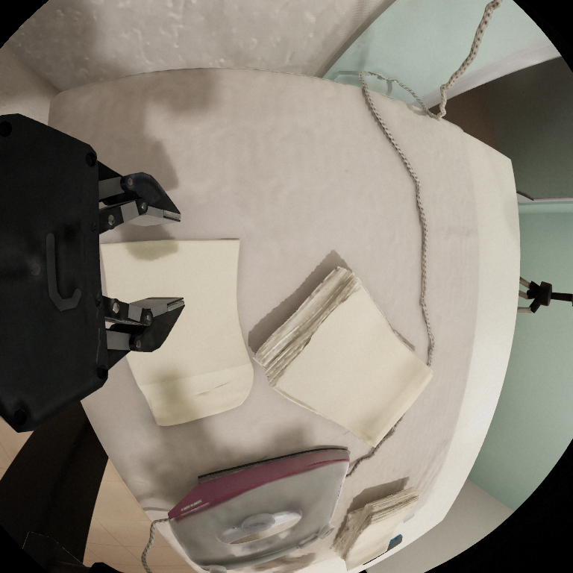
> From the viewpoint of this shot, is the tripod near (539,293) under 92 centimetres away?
yes
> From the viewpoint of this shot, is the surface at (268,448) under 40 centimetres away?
yes
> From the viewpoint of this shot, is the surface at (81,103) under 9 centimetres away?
no
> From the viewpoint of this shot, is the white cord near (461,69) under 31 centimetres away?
yes
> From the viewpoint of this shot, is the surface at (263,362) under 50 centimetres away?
yes
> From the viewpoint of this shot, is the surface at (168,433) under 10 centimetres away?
no
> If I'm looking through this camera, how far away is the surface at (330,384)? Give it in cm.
about 23.3 centimetres
